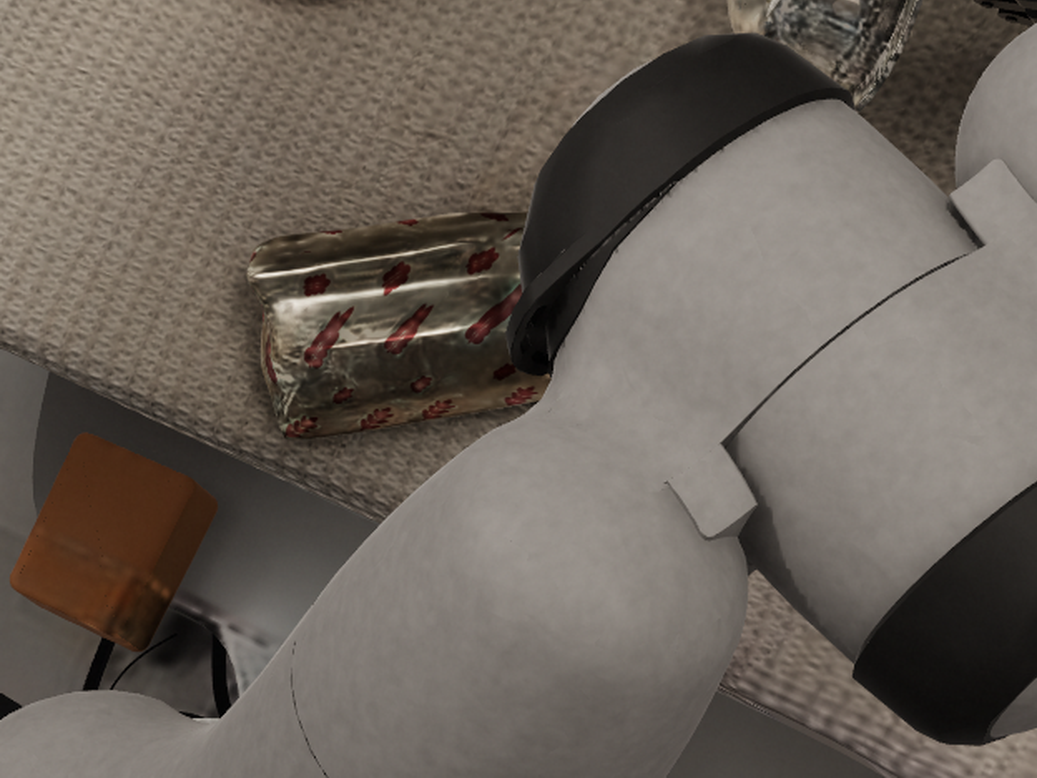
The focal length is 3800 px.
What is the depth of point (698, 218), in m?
1.040
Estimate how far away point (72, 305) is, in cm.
168.8
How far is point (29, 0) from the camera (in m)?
1.754
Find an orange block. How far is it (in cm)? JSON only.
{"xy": [127, 582], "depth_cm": 234.0}
